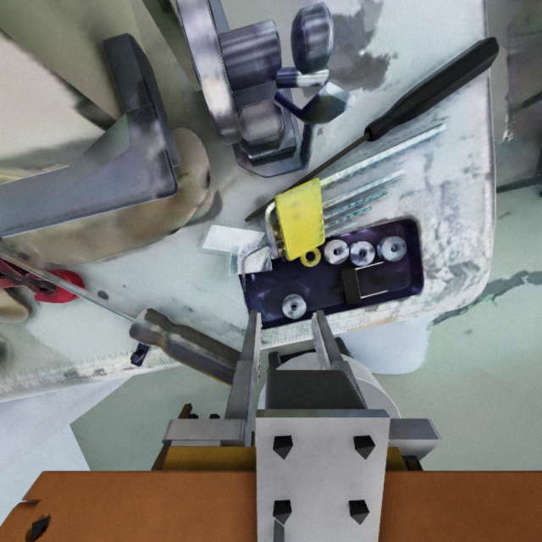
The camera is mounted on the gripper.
What depth would a depth sensor at the camera report for the black pronged block? Round it. Don't use digits. nineteen centimetres
Is the gripper's aim off the dark bobbin winder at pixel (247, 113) by no more than 5 centimetres? Return a boolean. false
Compute the depth of the black screwdriver at pixel (428, 91) in camera coordinates. Round it. Don't use digits. fourteen centimetres
need to line the fingers up with the black pronged block, which way, left or right? right
sideways offset the black screwdriver at pixel (428, 91) vs gripper
Round it. Don't use digits. right ten centimetres
Which is closer, the dark grey lever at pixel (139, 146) or the flat silvery-white sheet at pixel (216, 237), to the gripper fingertips? the flat silvery-white sheet
Right or left: which way to slide the gripper toward the spot at (107, 286)? left
